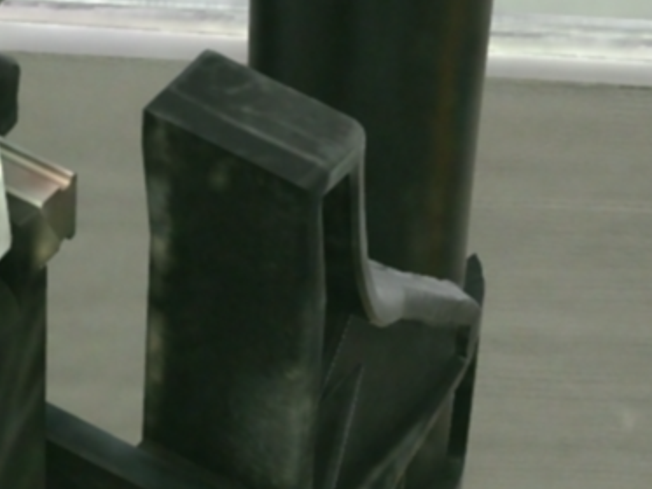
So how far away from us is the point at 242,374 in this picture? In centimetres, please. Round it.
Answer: 46
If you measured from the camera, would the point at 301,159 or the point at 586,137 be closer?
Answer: point at 301,159
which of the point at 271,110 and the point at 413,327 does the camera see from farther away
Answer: point at 413,327
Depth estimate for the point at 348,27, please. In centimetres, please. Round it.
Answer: 57
